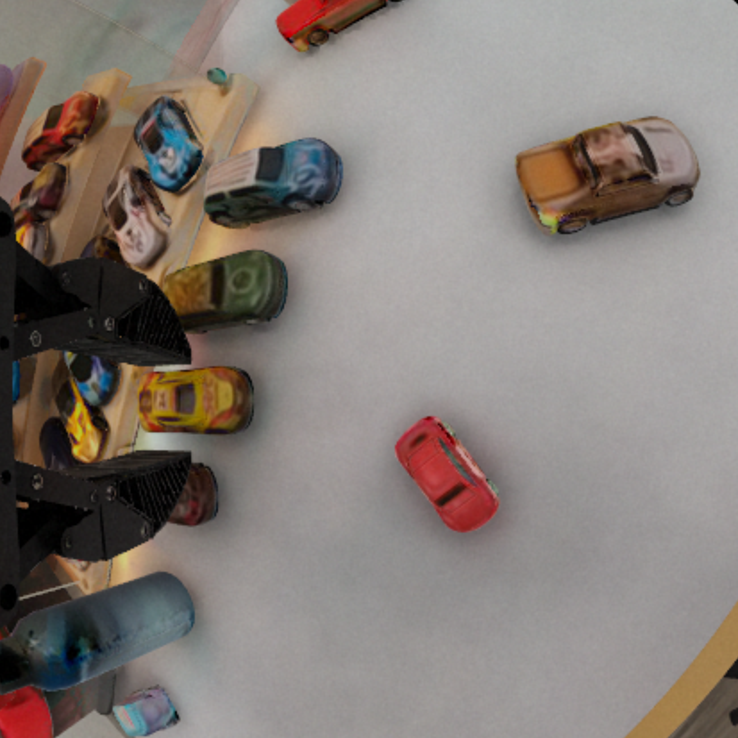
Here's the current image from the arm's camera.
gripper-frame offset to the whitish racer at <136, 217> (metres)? Left 0.025 m, up 0.094 m, forward 0.007 m
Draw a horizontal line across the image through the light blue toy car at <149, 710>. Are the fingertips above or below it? Above
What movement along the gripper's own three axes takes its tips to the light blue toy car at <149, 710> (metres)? Left 0.049 m, down 0.188 m, forward 0.033 m
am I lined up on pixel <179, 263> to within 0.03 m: No
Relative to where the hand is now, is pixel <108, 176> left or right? Left
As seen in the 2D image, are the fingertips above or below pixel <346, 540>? Above
